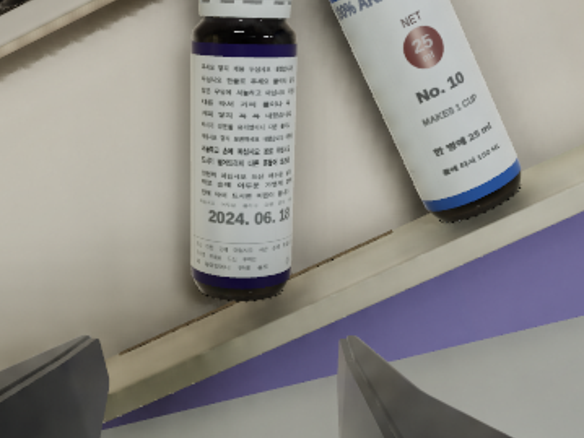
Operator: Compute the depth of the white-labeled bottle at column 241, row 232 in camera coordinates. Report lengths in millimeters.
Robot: 200mm
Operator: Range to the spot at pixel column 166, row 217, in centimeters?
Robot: 22.5cm
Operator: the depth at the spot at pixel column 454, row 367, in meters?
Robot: 0.236m
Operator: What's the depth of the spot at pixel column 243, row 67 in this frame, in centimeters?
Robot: 19.2cm
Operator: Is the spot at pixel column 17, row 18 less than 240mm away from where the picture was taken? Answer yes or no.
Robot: yes
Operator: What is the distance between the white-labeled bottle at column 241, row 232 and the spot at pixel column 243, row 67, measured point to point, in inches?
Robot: 1.4in
